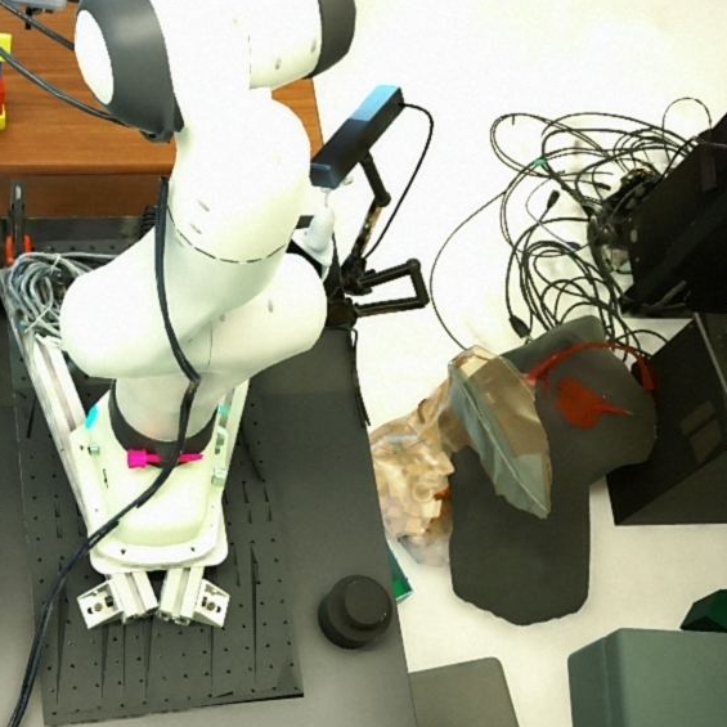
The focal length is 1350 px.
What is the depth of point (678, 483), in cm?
238.0
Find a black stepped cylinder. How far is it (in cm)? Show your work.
Location: (349, 619)
Edges: (330, 588), (378, 636)
Span in pixels = √((378 - 330)² + (636 - 588)²) = 68 px
Real span ≈ 7.9 cm
Distance from the camera = focal length × real span / span in pixels = 1350 × 7.9 / 68 = 156.8 cm
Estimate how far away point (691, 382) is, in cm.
233.3
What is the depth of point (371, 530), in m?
1.675
